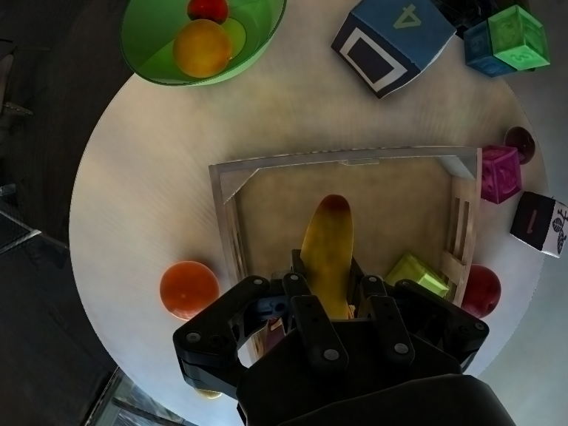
(1) Sideways, where's the leaf picture cube near (549, 226) compared to the fingertips, in centimetres?
Solution: right by 34.0 centimetres
(2) Find how much the orange fruit near (210, 49) is above or below the end effector axis, per the wrist camera. (in centimetres)
Solution: up by 17.1 centimetres
(3) Looking at this frame, should the TCP go left to align with the green block near (508, 46)? True or false?
Solution: false
